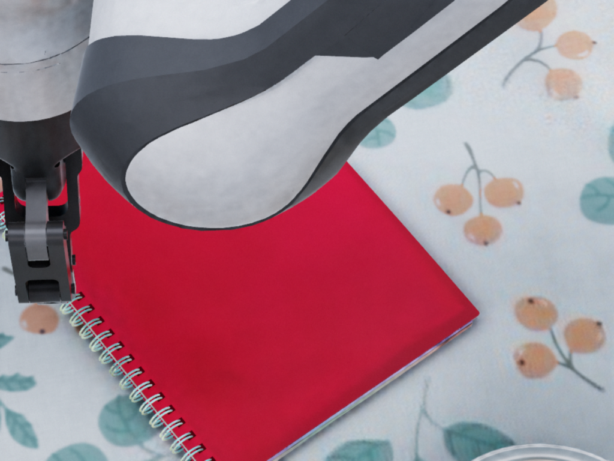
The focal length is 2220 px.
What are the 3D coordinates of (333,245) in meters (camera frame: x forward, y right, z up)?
(1.177, 0.014, -0.008)

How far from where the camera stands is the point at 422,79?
2.509ft

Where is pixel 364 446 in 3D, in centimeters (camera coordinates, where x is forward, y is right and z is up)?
(113.4, 3.0, -11.0)

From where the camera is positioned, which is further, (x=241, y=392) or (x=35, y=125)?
(x=241, y=392)

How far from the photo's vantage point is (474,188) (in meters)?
1.206

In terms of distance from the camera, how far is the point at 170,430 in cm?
113.3

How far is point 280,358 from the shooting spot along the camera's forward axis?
1.146 metres

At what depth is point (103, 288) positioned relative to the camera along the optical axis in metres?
1.161

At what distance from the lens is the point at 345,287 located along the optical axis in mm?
1166

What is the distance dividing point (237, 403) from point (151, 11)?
0.384m

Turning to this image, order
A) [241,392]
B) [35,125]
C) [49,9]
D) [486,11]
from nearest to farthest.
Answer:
[486,11], [49,9], [35,125], [241,392]

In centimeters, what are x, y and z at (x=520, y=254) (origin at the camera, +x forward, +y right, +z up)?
(118.9, 11.4, -1.3)

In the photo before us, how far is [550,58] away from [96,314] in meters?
0.297

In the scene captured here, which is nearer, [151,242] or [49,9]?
[49,9]

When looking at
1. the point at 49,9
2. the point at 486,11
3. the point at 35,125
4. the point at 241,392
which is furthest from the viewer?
the point at 241,392

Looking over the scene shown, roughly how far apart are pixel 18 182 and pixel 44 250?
0.033 metres

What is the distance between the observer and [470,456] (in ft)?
3.720

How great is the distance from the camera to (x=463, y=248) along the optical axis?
1.189 m

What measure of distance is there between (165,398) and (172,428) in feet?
0.061

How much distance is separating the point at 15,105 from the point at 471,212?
1.165 ft

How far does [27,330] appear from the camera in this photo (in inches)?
45.66

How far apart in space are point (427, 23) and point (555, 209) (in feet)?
1.568

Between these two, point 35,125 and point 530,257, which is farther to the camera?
point 530,257
